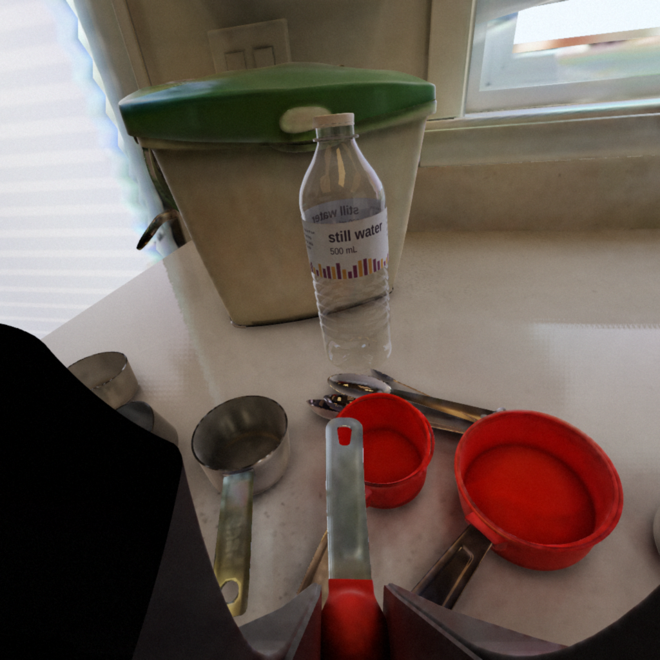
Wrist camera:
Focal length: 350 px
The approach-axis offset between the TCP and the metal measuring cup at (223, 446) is 151 millimeters.
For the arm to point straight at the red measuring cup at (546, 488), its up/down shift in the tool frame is 36 millimeters down.
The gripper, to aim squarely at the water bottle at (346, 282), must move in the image up.
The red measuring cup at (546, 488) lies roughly 155 millimeters from the fingertips.
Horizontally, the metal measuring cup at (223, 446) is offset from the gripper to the left.
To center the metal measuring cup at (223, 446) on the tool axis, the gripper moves 83 millimeters left and 42 millimeters down.
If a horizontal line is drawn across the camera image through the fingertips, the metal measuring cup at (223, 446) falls above it.
